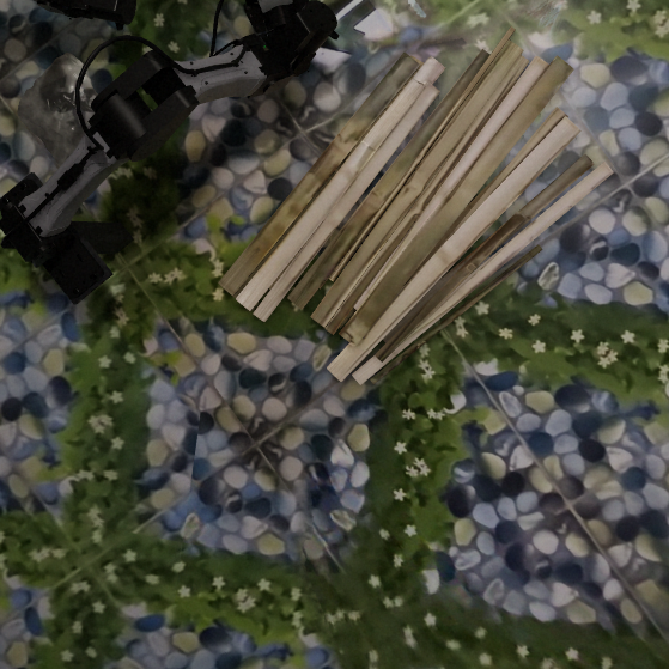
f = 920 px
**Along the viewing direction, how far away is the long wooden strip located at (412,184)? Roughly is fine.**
1.7 meters.

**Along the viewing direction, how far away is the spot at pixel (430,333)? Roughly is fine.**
1.7 meters.

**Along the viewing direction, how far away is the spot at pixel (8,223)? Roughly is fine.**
1.4 meters.

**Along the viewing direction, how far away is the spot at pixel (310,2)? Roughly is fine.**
1.4 meters.

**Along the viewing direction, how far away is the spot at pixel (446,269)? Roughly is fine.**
1.7 meters.

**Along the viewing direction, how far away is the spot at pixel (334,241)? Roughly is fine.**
1.7 meters.

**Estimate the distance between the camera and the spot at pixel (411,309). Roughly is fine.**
1.7 meters.

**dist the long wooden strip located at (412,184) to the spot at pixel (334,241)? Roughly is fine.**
0.2 meters.

